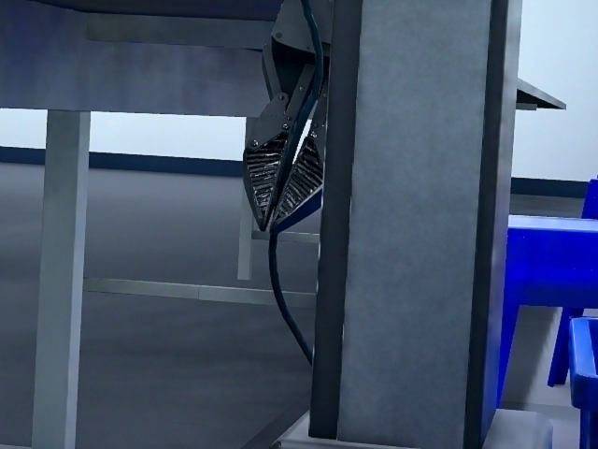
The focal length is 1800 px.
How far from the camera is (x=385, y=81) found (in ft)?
3.138

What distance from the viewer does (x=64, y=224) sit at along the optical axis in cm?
202.3

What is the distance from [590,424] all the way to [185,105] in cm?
130.3

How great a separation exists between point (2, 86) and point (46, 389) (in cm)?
43.0

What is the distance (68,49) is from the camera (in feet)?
6.404

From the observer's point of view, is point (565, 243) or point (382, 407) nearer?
point (382, 407)

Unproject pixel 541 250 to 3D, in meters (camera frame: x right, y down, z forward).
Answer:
(0.252, 0.027, 1.868)

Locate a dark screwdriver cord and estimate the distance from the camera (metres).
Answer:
[298, 133], 1.175 metres

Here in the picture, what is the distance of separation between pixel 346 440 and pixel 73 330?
3.620 feet

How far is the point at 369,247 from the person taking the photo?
0.963 m

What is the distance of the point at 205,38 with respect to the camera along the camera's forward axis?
6.527 feet

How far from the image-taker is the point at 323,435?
3.202 feet

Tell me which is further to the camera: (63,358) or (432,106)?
(63,358)

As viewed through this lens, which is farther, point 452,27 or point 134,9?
point 134,9

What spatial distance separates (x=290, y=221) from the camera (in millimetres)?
1172

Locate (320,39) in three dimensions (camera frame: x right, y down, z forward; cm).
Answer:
(1.4, -12.1, 117.6)

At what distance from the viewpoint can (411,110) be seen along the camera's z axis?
955 millimetres

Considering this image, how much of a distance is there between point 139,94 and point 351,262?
132.2 cm
